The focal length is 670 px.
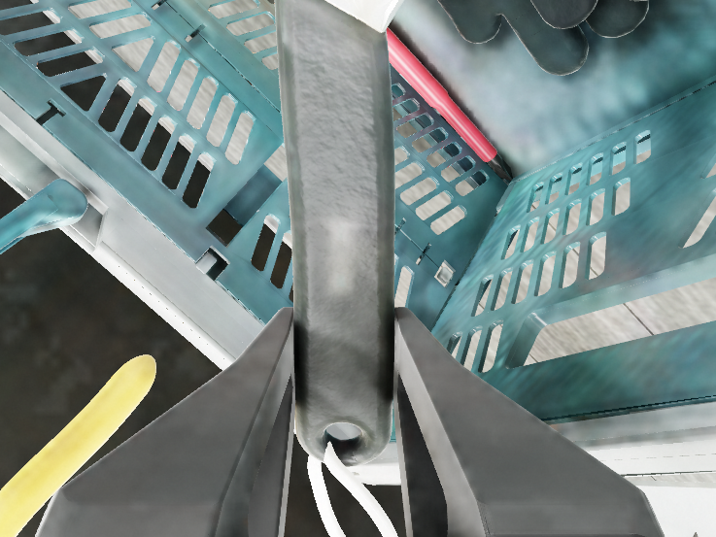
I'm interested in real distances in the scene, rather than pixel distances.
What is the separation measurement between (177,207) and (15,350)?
161 mm

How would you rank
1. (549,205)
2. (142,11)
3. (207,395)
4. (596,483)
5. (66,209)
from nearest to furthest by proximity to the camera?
(596,483) → (207,395) → (66,209) → (142,11) → (549,205)

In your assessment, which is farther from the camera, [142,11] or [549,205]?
[549,205]

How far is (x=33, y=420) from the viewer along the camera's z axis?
314 millimetres

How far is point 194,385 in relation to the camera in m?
0.361

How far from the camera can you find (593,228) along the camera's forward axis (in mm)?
210

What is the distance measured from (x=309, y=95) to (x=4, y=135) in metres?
0.127

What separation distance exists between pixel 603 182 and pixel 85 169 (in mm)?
166

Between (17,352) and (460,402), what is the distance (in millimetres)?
282

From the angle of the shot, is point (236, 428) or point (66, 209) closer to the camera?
point (236, 428)

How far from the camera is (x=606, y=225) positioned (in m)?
0.205

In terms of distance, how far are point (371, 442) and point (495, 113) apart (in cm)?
17.1

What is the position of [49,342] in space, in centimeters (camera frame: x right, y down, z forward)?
(-15.1, 3.6, 32.6)

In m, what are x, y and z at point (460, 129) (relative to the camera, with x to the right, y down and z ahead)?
(0.042, -0.058, 0.278)

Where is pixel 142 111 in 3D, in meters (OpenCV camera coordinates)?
(-0.125, -0.091, 0.383)

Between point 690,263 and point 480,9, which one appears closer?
point 690,263

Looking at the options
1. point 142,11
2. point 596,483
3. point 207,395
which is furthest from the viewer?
point 142,11

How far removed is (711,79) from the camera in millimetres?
221

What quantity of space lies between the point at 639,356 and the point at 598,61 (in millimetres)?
128

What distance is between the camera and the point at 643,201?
198 millimetres

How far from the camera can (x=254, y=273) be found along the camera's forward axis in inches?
8.62

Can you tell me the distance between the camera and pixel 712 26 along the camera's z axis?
0.210 m

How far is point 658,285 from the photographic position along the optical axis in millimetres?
172
